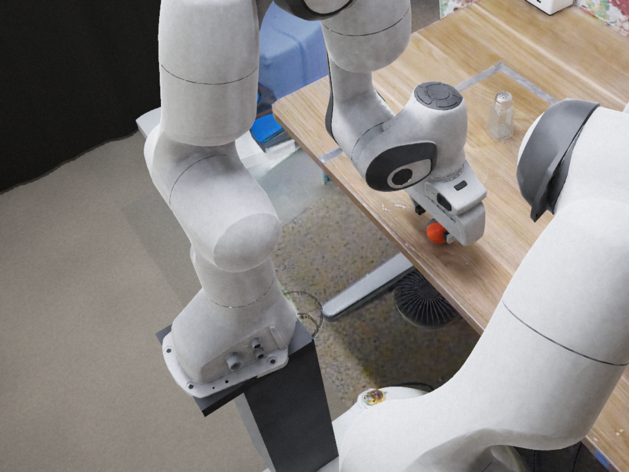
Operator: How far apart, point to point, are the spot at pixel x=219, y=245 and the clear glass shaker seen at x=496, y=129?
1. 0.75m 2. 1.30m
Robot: 1
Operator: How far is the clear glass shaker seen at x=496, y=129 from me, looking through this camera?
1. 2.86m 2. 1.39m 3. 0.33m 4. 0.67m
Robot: 2
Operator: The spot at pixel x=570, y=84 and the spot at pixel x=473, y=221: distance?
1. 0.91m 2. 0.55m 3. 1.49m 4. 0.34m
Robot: 2
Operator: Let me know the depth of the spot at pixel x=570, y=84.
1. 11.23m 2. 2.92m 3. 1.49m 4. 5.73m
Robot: 3
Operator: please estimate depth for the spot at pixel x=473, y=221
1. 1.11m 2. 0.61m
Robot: 1
